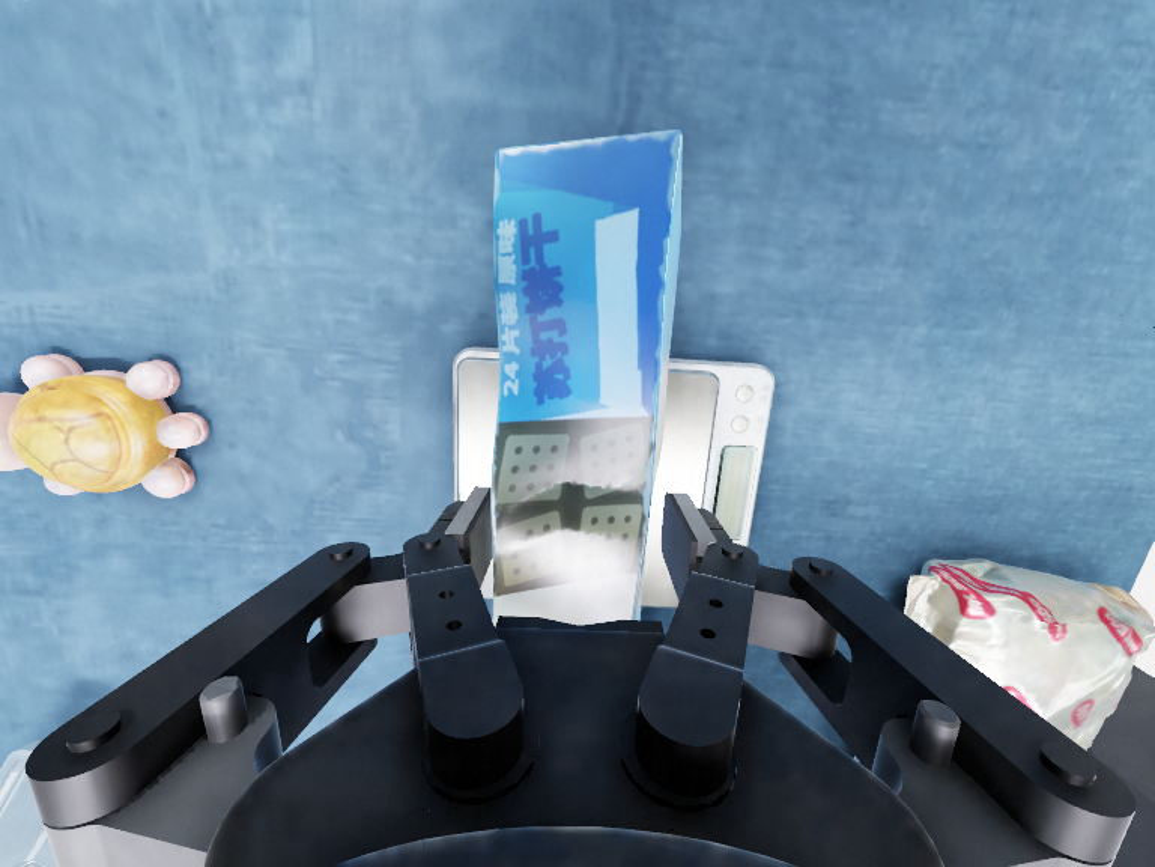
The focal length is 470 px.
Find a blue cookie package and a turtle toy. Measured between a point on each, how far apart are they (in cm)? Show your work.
Blue cookie package: pixel (609, 259), depth ≈ 11.9 cm
Turtle toy: pixel (63, 440), depth ≈ 16.6 cm
Difference across the image ≈ 19.6 cm
Depth difference = 16.6 − 11.9 = 4.7 cm
Straight-line distance = √(difference across the image² + depth difference²) = √(19.6² + 4.7²) = 20.2 cm
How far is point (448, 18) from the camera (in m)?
0.158
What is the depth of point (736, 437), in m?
0.184
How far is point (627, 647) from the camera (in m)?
0.080
